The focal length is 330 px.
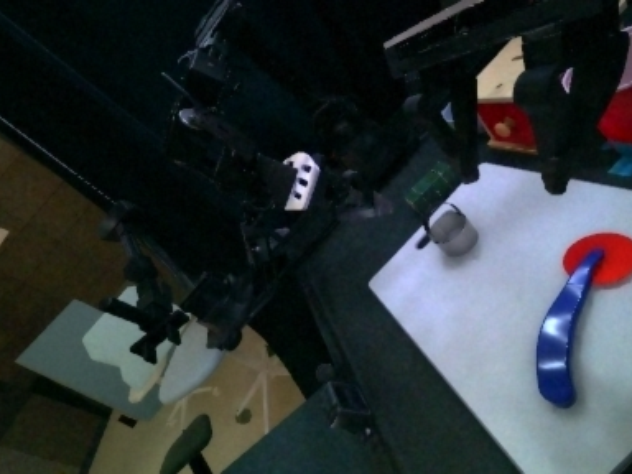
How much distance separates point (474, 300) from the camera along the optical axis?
1.238 feet

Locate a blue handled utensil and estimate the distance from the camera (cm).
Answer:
(614, 260), 28.5 cm

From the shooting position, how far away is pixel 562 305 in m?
0.290

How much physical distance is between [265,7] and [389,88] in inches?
14.32

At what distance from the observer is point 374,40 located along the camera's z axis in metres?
0.835

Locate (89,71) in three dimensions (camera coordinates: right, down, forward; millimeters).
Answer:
(-483, -357, 751)

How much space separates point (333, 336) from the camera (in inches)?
21.46

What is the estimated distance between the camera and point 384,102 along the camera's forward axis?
0.910 meters

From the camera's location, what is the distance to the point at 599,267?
291 millimetres

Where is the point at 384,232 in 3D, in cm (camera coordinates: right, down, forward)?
(13.3, -0.7, 62.0)

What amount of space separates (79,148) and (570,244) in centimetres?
98.8

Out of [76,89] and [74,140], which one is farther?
[74,140]

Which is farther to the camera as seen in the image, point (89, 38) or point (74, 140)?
point (74, 140)

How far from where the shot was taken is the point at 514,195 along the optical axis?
42.9 cm

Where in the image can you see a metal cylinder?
(461,247)

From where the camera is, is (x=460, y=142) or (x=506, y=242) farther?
(x=506, y=242)

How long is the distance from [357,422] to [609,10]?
412 millimetres

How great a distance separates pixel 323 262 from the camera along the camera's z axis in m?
0.726

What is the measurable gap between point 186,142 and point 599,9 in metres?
0.314
